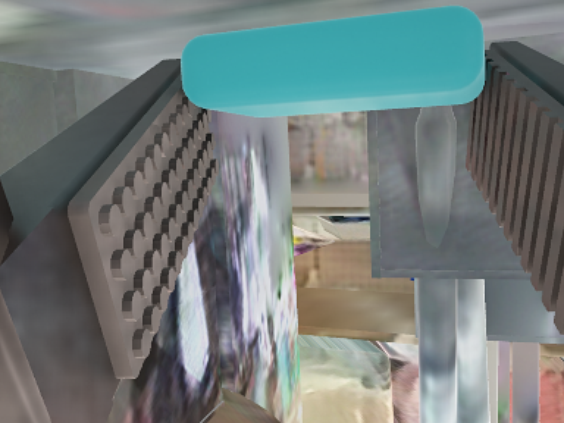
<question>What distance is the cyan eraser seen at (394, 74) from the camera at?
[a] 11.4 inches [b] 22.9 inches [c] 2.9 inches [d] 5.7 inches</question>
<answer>[c] 2.9 inches</answer>
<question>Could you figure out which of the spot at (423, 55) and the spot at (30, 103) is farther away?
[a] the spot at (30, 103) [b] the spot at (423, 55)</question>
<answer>[a] the spot at (30, 103)</answer>
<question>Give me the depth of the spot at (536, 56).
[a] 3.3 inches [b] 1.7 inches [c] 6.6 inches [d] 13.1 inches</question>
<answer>[a] 3.3 inches</answer>
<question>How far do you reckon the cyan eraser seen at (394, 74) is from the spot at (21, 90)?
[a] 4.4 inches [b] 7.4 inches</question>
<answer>[a] 4.4 inches</answer>
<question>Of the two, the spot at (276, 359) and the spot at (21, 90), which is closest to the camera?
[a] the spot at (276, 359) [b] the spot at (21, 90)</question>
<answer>[b] the spot at (21, 90)</answer>
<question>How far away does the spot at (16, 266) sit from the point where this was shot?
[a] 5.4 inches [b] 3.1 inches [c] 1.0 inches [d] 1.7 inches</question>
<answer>[d] 1.7 inches</answer>
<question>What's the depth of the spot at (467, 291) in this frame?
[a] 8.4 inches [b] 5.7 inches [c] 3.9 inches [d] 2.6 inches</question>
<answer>[b] 5.7 inches</answer>
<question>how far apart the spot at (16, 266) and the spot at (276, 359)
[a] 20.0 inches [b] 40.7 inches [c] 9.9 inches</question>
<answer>[c] 9.9 inches</answer>
